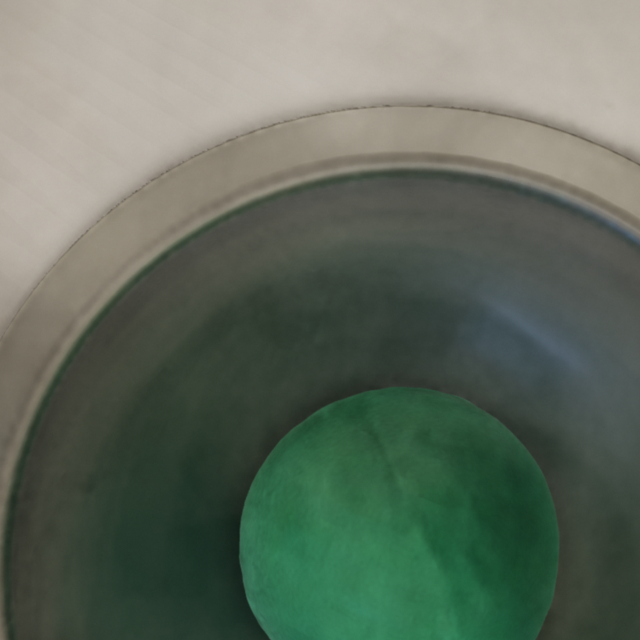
Question: Is distance camera to point 569,48 smaller than 6.6 cm? True or false?
Answer: False.

Question: Work out how far point 61,309 is from the green round toy at 346,527.
Answer: About 6 cm.

Question: What's the distance to the green round toy at 346,527 from the camera position?
Answer: About 15 cm.

Question: Is point 59,229 more remote from the camera than point 475,269? True or false?
Answer: False.

